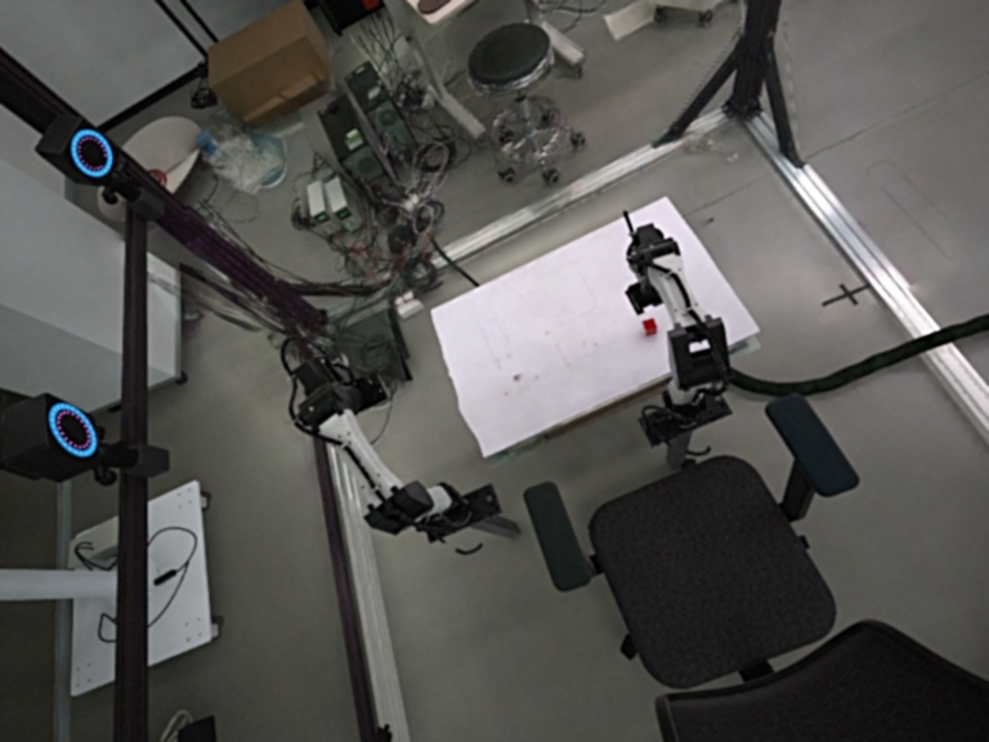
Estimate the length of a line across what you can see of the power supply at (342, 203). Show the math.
Physical size ≈ 26.9 cm
Edge pixels: (331, 180), (355, 229)
Apparent size = √((355 - 331)² + (229 - 180)²) = 55 px
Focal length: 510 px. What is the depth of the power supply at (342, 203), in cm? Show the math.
Distance = focal length · physical size / apparent size = 510 · 26.9 / 55 = 249.4 cm
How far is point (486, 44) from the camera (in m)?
2.032
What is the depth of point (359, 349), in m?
2.327
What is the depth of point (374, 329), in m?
2.347
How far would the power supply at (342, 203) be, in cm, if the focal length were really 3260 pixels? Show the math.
Distance = focal length · physical size / apparent size = 3260 · 26.9 / 55 = 1594.4 cm
